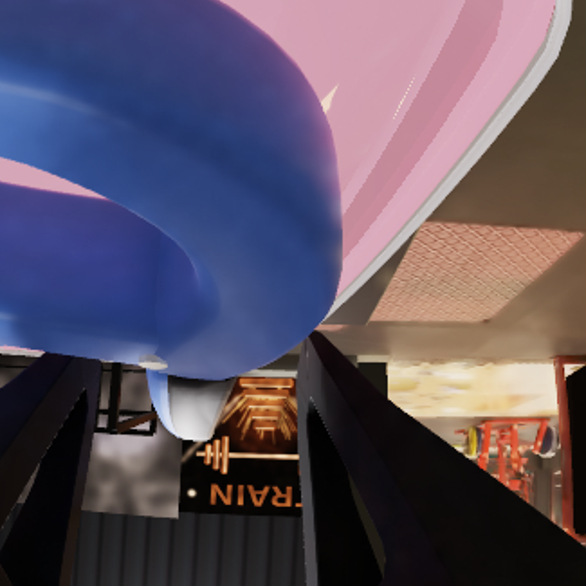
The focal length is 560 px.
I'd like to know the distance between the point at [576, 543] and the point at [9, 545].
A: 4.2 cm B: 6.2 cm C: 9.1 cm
C
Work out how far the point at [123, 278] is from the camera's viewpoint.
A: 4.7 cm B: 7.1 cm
B
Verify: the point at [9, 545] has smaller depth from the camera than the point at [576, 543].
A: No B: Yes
A
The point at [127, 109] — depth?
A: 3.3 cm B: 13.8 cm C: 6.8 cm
A
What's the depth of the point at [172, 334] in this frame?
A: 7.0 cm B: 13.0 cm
A
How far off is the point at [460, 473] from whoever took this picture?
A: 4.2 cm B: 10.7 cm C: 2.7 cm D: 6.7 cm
D
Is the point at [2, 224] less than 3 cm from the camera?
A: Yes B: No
B
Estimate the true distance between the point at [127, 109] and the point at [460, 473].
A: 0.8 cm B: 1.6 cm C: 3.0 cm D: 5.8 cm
D
